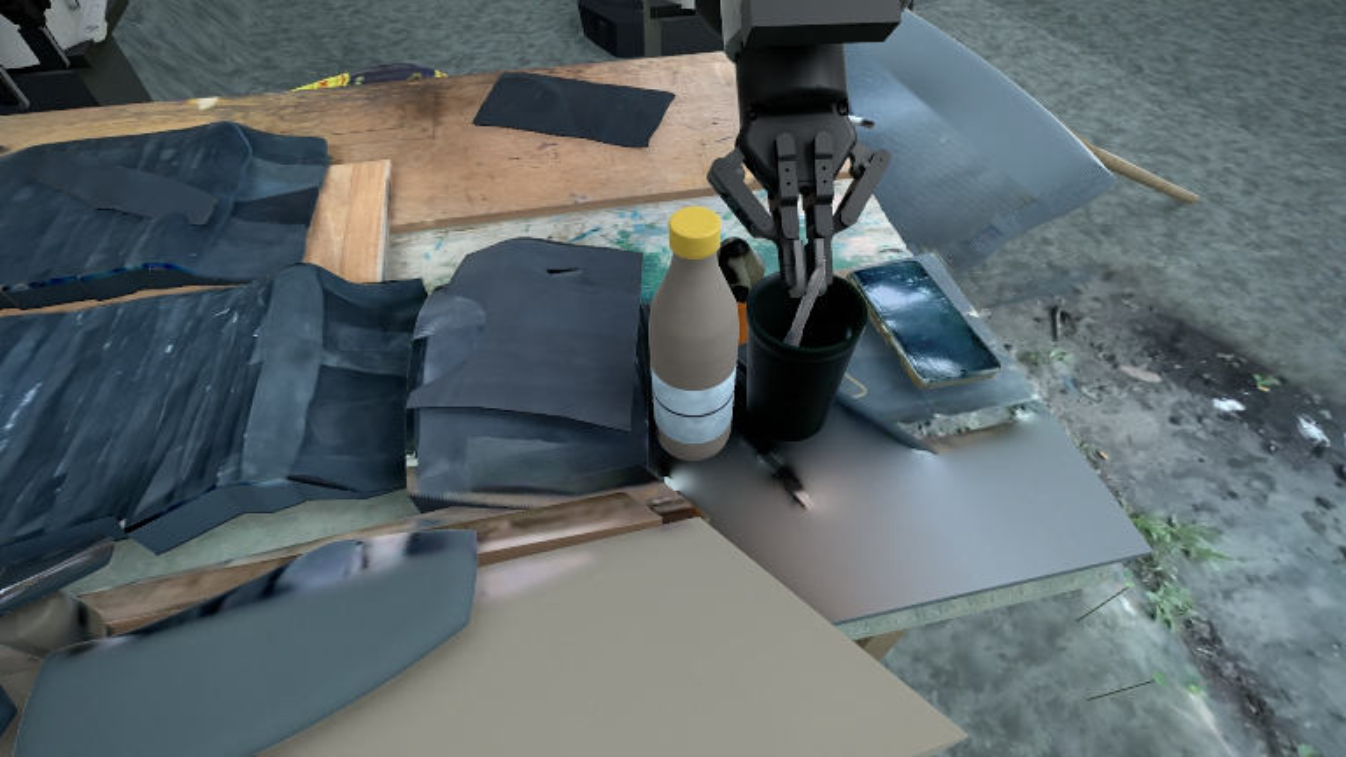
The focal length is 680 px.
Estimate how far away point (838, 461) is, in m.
0.544
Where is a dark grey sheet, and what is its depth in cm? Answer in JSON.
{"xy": [552, 111], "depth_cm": 86.5}
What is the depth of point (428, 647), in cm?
39.7
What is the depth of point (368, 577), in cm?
41.7
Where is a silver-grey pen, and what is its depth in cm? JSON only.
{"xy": [819, 277], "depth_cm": 44.6}
